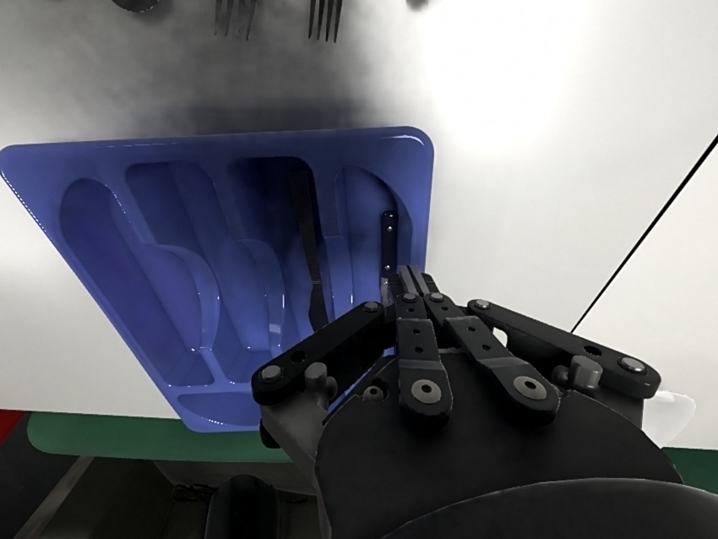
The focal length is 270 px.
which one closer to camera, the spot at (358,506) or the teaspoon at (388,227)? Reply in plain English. The spot at (358,506) and the teaspoon at (388,227) differ in depth, and the closer of them is the spot at (358,506).
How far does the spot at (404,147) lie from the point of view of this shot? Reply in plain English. The range from the camera to the spot at (404,147) is 16.6 centimeters.
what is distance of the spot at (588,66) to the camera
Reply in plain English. Seen from the camera, the spot at (588,66) lies at a depth of 17.5 centimeters.
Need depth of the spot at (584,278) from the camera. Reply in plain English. The camera sees the spot at (584,278) at a depth of 27.9 centimeters.
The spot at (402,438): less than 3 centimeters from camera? No.
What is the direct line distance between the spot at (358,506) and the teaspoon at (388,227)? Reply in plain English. Measured point to point, the spot at (358,506) and the teaspoon at (388,227) are 20.1 centimeters apart.
